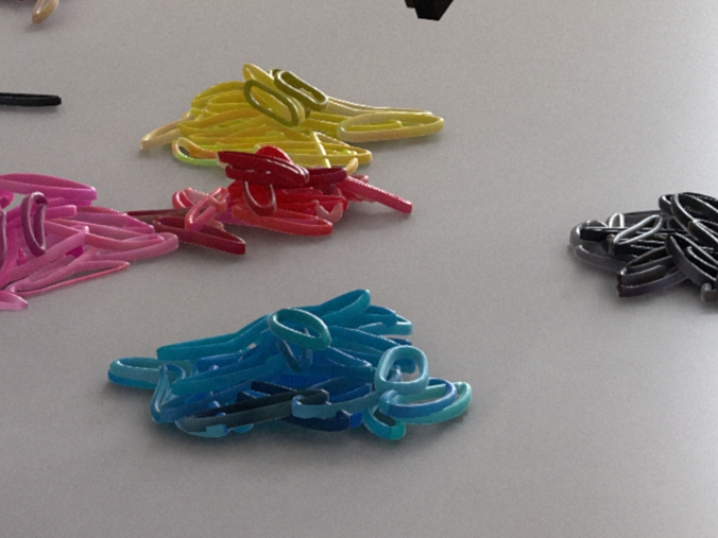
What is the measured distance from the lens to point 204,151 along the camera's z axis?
2.042ft

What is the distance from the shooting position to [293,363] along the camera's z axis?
467 millimetres

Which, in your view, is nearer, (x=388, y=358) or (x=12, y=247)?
(x=388, y=358)

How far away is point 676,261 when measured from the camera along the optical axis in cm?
52.6

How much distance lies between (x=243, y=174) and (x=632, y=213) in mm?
84

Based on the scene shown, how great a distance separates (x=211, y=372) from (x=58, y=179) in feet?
0.367

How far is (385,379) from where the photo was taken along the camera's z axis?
1.529 feet

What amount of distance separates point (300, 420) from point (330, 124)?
0.594 ft

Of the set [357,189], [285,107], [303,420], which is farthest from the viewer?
[285,107]

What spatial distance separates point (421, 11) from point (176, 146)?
19.4 cm

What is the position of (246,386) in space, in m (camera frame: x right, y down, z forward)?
(-0.020, 0.021, 0.470)

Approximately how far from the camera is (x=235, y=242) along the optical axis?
21.86 inches

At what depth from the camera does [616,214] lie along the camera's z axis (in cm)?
56.2

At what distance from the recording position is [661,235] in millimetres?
544

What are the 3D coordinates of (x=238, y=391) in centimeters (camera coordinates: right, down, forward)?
(-2.1, 2.1, 46.9)

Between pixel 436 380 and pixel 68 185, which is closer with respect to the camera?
pixel 436 380

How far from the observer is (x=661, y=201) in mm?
556
